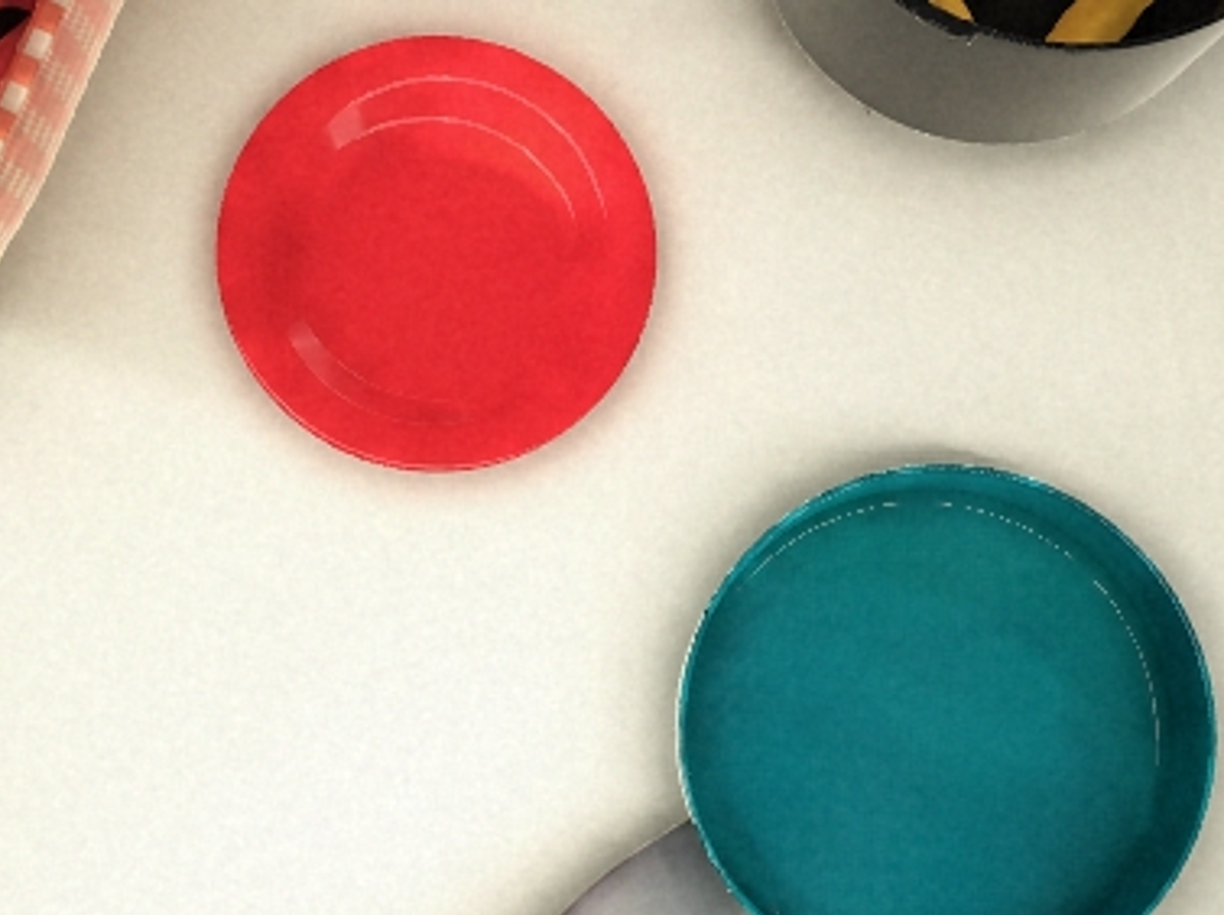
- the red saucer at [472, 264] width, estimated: 9.6 cm
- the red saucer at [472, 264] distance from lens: 51.3 cm
